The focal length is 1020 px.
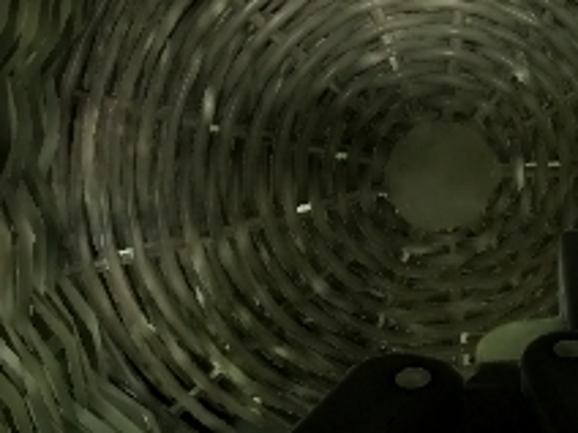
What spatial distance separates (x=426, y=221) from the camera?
0.823ft

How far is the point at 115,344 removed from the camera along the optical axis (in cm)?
26.3

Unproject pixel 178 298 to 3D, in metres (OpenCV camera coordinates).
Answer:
(-0.025, 0.019, 0.260)

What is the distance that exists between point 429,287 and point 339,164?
38 millimetres

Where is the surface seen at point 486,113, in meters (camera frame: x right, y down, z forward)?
(0.048, -0.025, 0.244)

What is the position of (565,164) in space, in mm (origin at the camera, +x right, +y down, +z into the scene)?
(68, -12, 246)

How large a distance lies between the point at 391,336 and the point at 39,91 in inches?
3.91

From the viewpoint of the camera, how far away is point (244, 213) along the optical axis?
0.252 m

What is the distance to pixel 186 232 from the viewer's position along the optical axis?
0.827ft

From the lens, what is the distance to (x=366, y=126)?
24.9cm

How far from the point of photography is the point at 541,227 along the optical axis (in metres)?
0.250

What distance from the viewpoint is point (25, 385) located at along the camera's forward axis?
0.748 ft

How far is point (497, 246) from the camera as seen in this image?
254mm

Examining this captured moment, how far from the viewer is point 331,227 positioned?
0.254 meters
